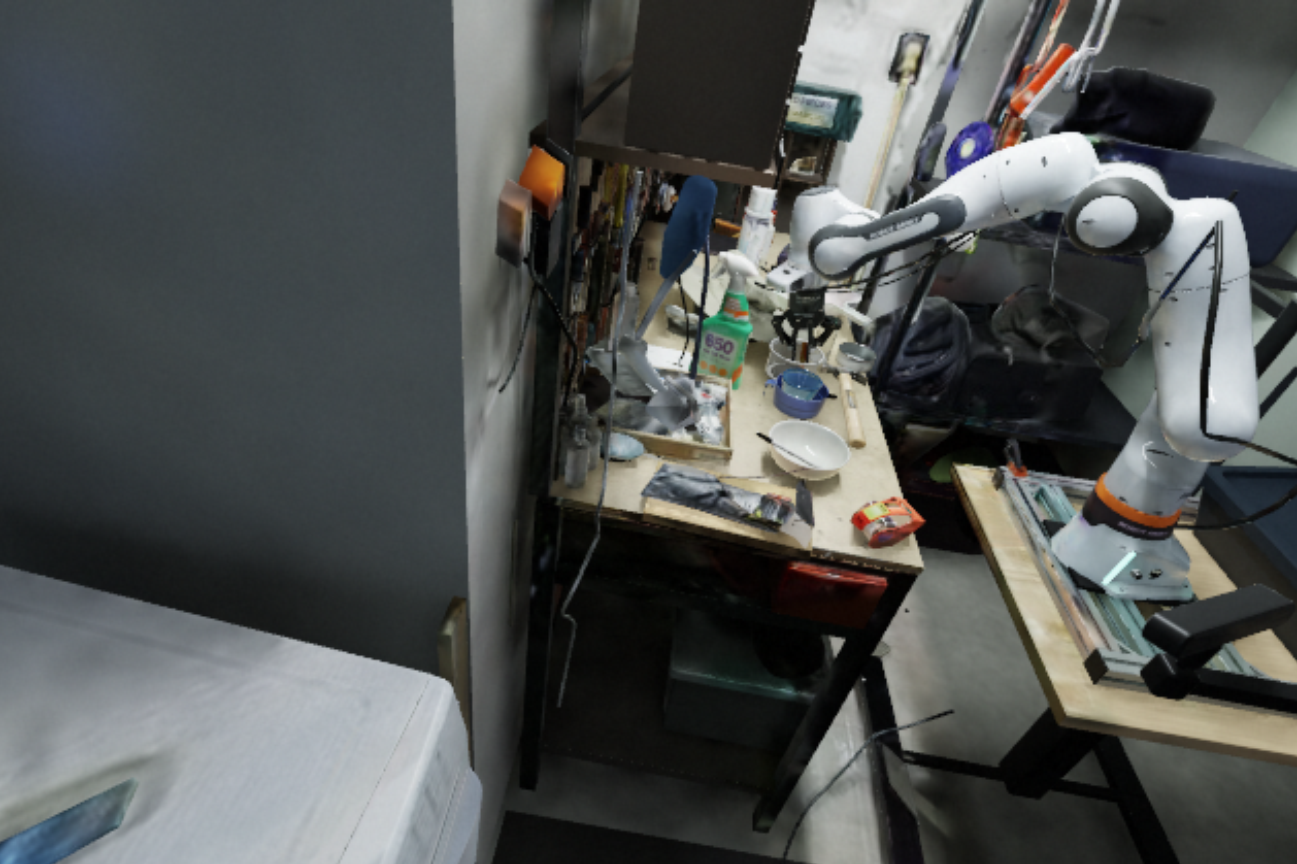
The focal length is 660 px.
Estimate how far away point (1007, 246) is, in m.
2.254
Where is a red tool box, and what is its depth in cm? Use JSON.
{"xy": [809, 596], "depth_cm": 106.8}
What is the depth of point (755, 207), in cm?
167.2
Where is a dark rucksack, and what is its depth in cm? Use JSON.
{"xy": [947, 335], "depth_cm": 193.6}
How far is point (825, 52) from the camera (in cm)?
199.6
